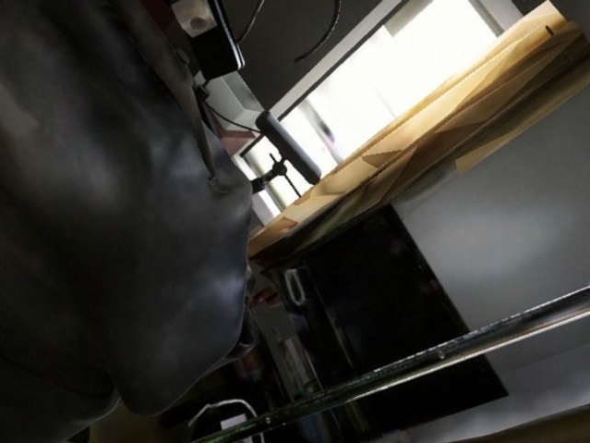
Q: What's the depth of the metal clothes rack near (505,334) in this frame?
A: From the viewpoint of this photo, the metal clothes rack near (505,334) is 45.4 centimetres away.
Q: What's the depth of the surface at (119,128) in this frame?
A: From the viewpoint of this photo, the surface at (119,128) is 18.7 centimetres away.
Q: What's the depth of the surface at (94,263) in this frame?
A: From the viewpoint of this photo, the surface at (94,263) is 20.9 centimetres away.
